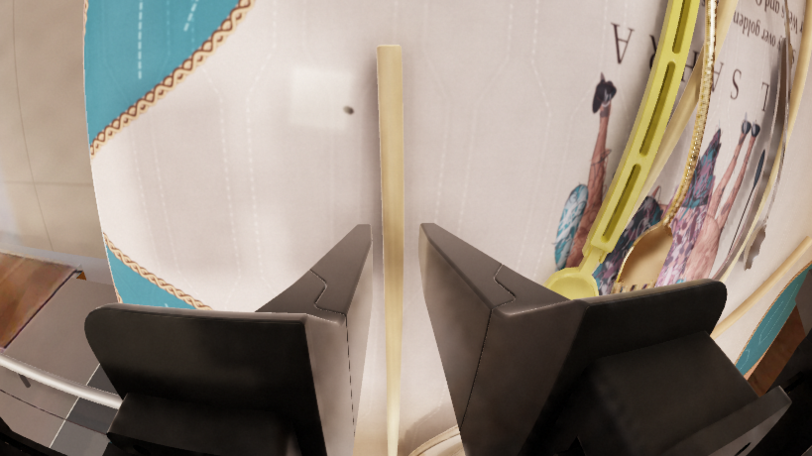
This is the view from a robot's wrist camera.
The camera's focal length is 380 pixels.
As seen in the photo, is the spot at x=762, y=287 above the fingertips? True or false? false
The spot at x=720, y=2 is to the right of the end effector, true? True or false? true
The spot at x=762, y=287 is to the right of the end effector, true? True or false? true
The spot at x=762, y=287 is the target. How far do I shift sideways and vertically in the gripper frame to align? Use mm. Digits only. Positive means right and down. 233, 46
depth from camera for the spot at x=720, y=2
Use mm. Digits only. 79
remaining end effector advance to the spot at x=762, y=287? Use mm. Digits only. 6
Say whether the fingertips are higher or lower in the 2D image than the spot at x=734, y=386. higher
